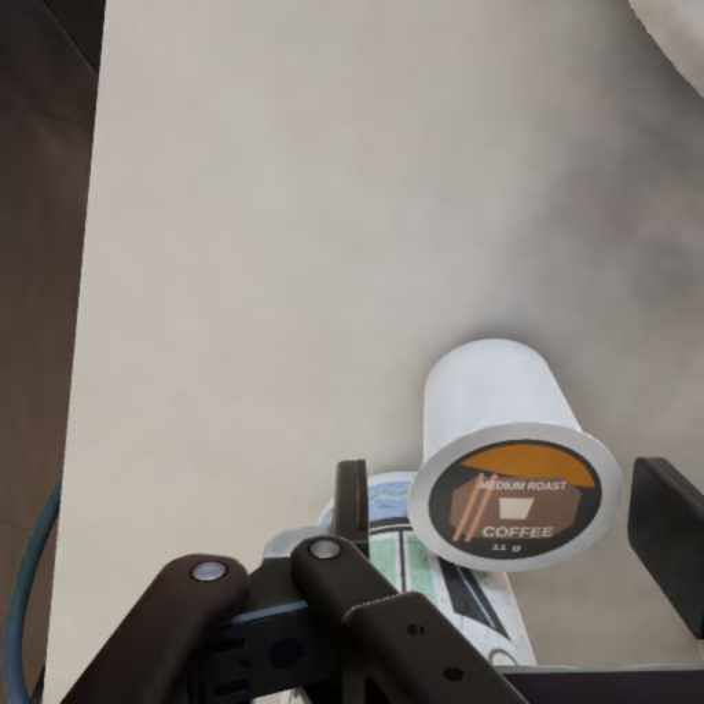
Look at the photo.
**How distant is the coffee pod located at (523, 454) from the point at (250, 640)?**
7.7 centimetres

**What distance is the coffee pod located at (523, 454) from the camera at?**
16.1 centimetres

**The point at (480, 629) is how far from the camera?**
17.8 centimetres

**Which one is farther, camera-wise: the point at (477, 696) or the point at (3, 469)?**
the point at (3, 469)

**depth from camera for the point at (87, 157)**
105.9 centimetres

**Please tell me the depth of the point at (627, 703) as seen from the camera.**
8.7 centimetres

